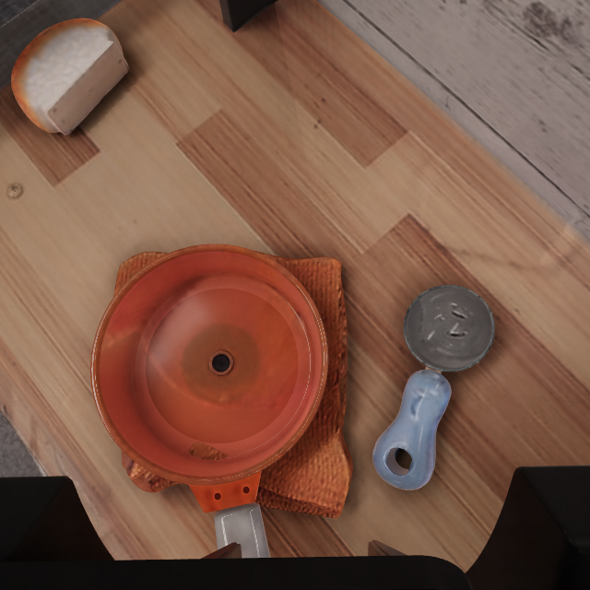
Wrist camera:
Query: From the fingertips, how far forward (along the gripper axis) is the scoop at (454, 317) (centimeters)?
Result: 8.3
Query: Shift needed to aim at the scoop at (454, 317), excluding any forward motion (centimeters)? Count left and down as positive.
Result: [-6.7, -4.4]
Query: What do the fingertips have to move, sideways, up/down and forward/back, to reach the spot at pixel (318, 428) (centimeters)? Positive means left and down and forward.
Result: [-0.6, -0.7, 5.4]
Query: How far ahead of your fingertips is the spot at pixel (346, 140), counting only the way the gripper faces (centimeters)?
Result: 13.9
Query: The spot at pixel (208, 82): left or right of the hand?
Result: left
